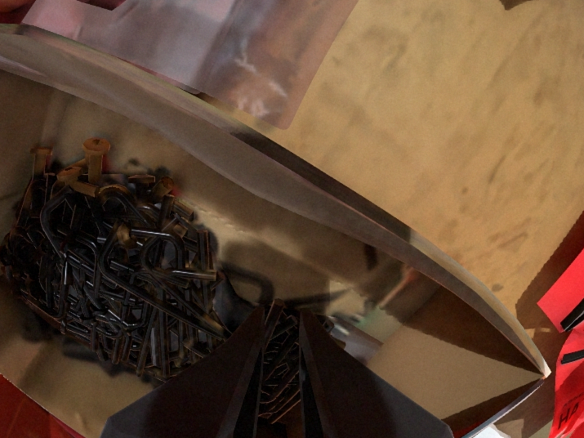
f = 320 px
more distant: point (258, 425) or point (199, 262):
point (258, 425)
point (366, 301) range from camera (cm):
12.9
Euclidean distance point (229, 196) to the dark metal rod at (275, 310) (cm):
4.6
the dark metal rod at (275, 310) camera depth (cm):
11.4
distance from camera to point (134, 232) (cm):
10.8
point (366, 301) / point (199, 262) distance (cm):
7.1
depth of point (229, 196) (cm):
11.5
